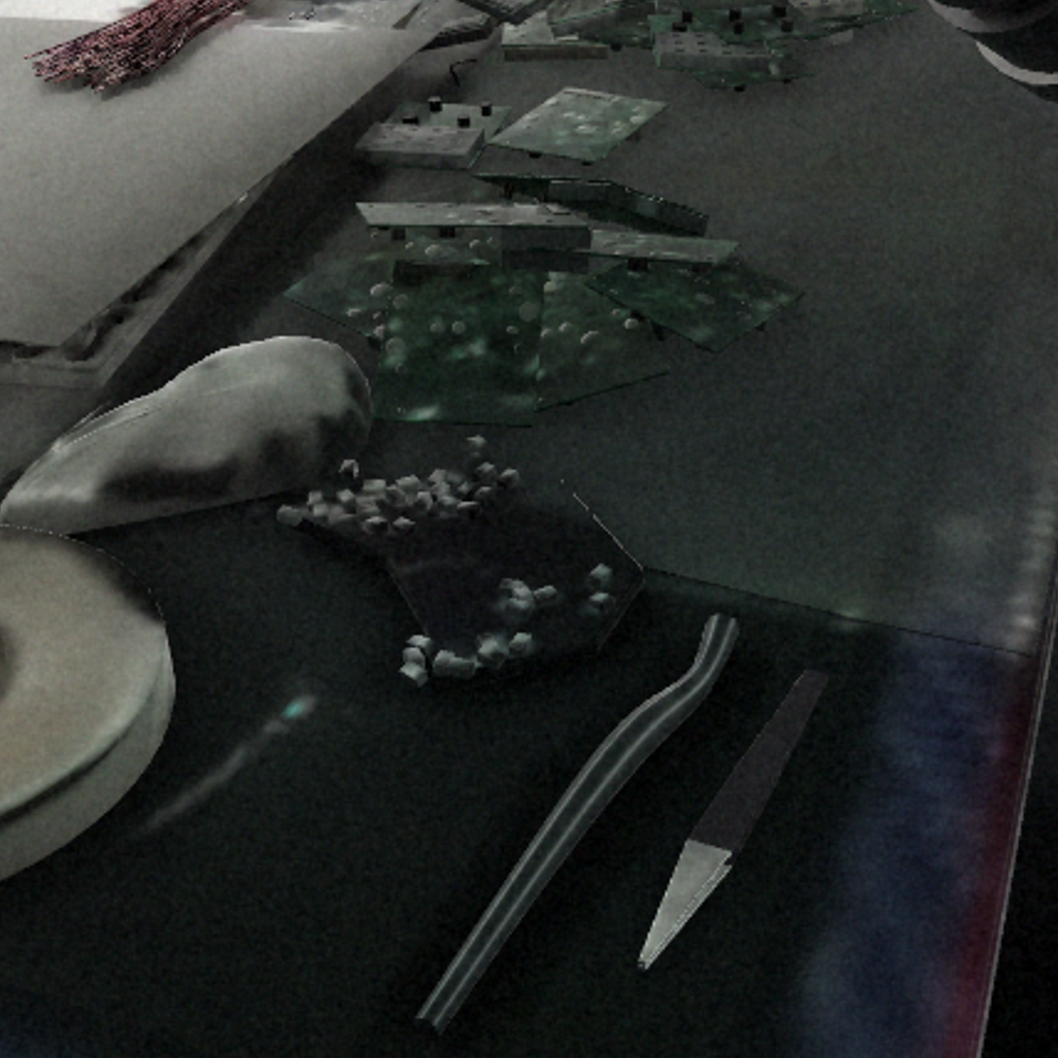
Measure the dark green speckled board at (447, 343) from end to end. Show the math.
Actual size ~ 5.6 cm
Opposite edges: (383, 338), (538, 350)
Apparent size = sqrt((538 - 383)**2 + (350 - 338)**2) = 155 px
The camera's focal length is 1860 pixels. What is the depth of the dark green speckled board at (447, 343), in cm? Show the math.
Distance = focal length * actual size / apparent size = 1860 * 5.6 / 155 = 67.2 cm
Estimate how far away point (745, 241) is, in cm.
77.8
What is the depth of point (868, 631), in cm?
55.1
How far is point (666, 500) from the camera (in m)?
0.611
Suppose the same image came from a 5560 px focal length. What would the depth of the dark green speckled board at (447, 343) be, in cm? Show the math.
Distance = focal length * actual size / apparent size = 5560 * 5.6 / 155 = 200.9 cm
